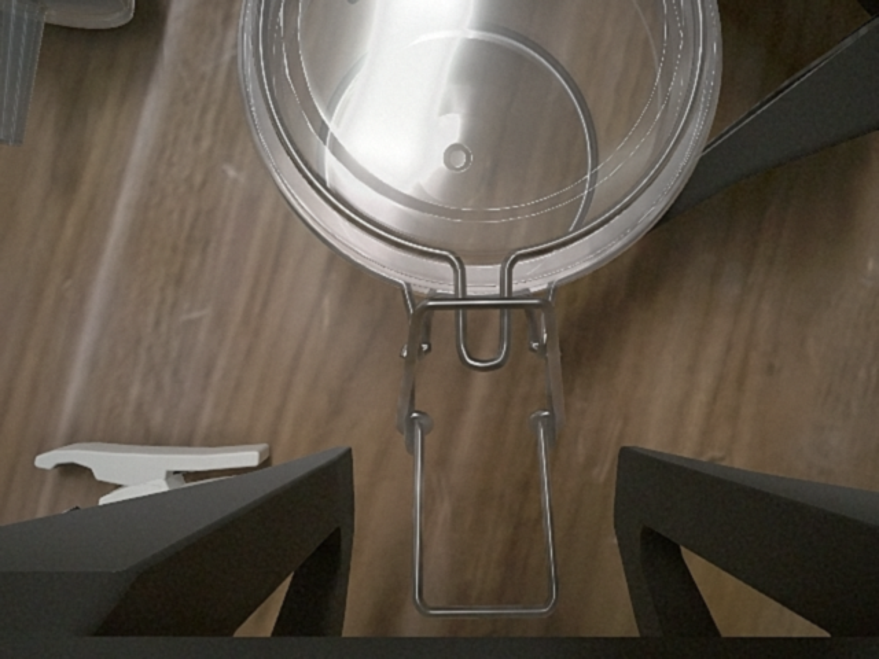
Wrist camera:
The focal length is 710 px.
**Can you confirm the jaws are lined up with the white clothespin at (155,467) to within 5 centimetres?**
No.

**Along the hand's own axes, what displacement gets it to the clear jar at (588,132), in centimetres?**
Right by 1.5 centimetres; up by 5.5 centimetres; forward by 0.6 centimetres.

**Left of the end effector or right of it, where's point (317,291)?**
Left.

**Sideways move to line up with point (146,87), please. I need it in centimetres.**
Left by 8.8 centimetres.

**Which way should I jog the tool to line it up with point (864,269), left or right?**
Right.

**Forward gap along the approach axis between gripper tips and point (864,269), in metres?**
0.087 metres.

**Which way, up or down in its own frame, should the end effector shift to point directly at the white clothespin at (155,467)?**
Down.

